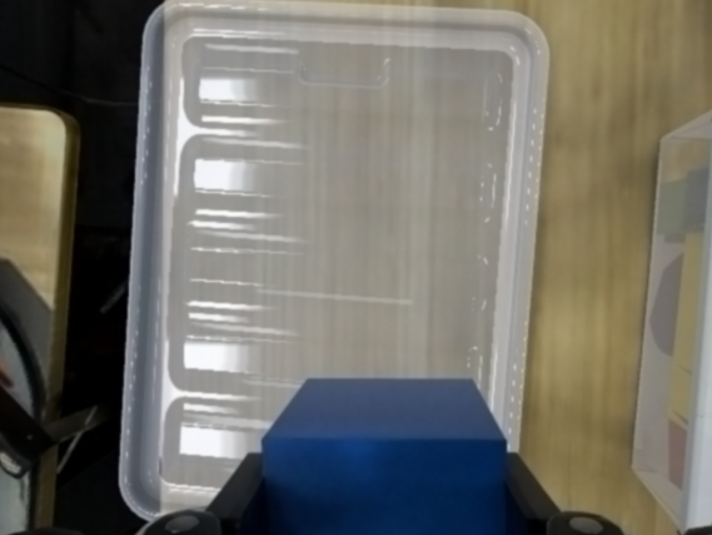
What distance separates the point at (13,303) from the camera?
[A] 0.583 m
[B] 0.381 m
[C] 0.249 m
B
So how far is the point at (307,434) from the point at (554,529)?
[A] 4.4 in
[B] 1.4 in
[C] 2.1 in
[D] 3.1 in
C
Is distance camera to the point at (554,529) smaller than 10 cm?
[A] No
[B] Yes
B
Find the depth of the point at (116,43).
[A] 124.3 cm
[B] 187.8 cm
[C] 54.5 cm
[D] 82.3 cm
A
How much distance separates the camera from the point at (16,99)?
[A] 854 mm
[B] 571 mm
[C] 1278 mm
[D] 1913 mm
C
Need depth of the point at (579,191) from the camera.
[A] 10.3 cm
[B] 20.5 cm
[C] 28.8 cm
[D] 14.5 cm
C
